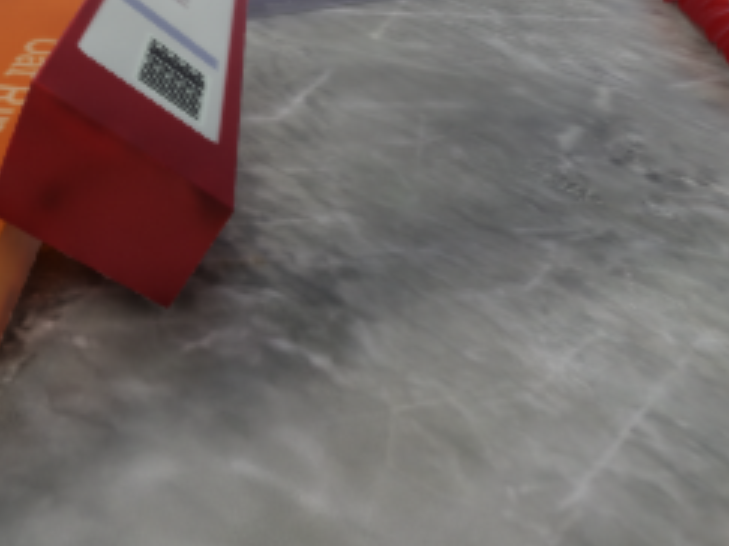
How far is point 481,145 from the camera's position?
0.29 metres

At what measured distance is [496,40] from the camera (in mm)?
400

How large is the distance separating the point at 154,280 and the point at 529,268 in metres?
0.13

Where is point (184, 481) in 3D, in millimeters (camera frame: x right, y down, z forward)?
(-42, 47, 126)

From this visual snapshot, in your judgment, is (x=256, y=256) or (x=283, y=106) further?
(x=283, y=106)

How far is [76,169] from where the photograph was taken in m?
0.13

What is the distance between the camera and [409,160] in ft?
0.86

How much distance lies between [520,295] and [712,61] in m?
0.31

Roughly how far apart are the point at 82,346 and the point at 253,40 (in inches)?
9.26

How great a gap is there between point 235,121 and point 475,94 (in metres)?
0.18

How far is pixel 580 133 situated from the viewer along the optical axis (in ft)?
1.04

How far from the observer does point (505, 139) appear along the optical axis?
29.6 cm

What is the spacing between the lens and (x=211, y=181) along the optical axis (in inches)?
5.86

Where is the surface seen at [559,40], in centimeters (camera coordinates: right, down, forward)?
(11.0, -14.2, 42.0)

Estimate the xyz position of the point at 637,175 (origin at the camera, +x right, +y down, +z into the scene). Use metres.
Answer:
(0.109, -0.040, 0.295)

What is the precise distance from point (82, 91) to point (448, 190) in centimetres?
15.4

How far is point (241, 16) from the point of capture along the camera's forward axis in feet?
0.82

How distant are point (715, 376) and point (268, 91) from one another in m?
0.20

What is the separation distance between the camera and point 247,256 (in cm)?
19.1
